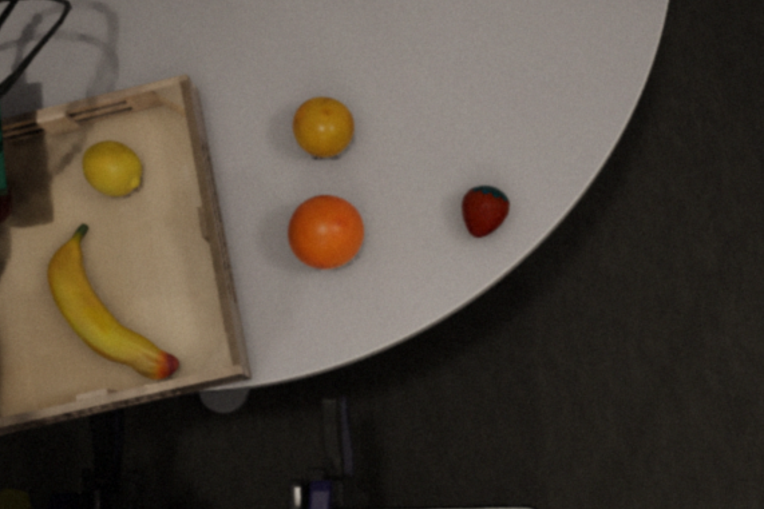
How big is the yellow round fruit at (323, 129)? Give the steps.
Real size ≈ 6.0 cm
Endpoints: (323, 96), (323, 157)
Size in the image = 157 − 96 = 61 px
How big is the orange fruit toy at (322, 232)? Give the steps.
Real size ≈ 7.2 cm
Endpoints: (287, 232), (363, 232)
Size in the image = 363 − 287 = 76 px
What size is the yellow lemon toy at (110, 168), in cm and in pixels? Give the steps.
Real size ≈ 5.7 cm
Endpoints: (83, 168), (141, 168)
Size in the image = 141 − 83 = 58 px
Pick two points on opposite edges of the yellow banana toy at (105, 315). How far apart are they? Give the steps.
Real size ≈ 15.6 cm
Endpoints: (59, 248), (147, 377)
Size in the image = √((147 − 59)² + (377 − 248)²) = 156 px
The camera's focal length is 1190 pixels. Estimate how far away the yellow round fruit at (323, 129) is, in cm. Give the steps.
Depth = focal length × real size ÷ size in the image = 1190 × 6.0 ÷ 61 = 117.0 cm
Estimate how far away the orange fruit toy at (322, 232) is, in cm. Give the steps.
Depth = focal length × real size ÷ size in the image = 1190 × 7.2 ÷ 76 = 112.7 cm
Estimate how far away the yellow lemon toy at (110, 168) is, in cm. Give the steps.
Depth = focal length × real size ÷ size in the image = 1190 × 5.7 ÷ 58 = 116.9 cm
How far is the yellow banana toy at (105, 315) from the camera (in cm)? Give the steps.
Depth = focal length × real size ÷ size in the image = 1190 × 15.6 ÷ 156 = 119.0 cm
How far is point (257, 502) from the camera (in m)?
1.819
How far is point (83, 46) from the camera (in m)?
1.262
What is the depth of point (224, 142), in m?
1.208
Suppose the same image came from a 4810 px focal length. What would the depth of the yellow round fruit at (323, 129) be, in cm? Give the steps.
Depth = focal length × real size ÷ size in the image = 4810 × 6.0 ÷ 61 = 473.1 cm
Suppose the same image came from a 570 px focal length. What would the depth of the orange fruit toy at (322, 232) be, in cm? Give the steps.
Depth = focal length × real size ÷ size in the image = 570 × 7.2 ÷ 76 = 54.0 cm
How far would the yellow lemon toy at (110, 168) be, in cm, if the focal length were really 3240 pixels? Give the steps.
Depth = focal length × real size ÷ size in the image = 3240 × 5.7 ÷ 58 = 318.4 cm
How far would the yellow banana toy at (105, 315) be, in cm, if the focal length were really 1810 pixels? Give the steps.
Depth = focal length × real size ÷ size in the image = 1810 × 15.6 ÷ 156 = 181.0 cm
